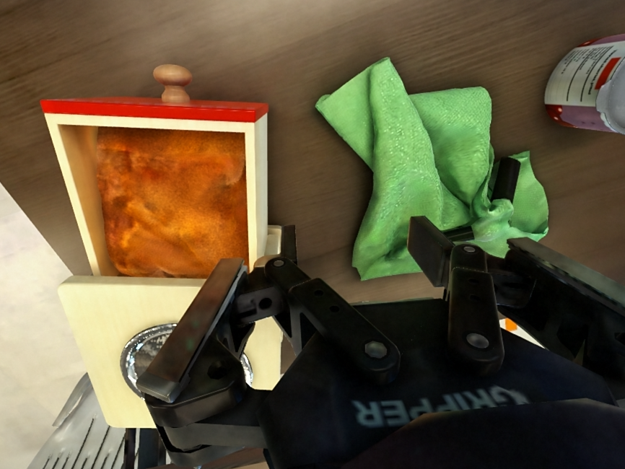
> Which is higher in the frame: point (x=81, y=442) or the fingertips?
the fingertips
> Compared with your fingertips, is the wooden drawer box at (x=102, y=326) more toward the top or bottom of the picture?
bottom
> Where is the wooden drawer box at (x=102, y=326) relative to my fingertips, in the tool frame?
16.6 cm to the left / 7.6 cm down / 1.0 cm forward
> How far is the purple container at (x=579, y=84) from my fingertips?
21.0 cm
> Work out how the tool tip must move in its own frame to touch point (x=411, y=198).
7.2 cm to the right / 1.4 cm down / 9.3 cm forward
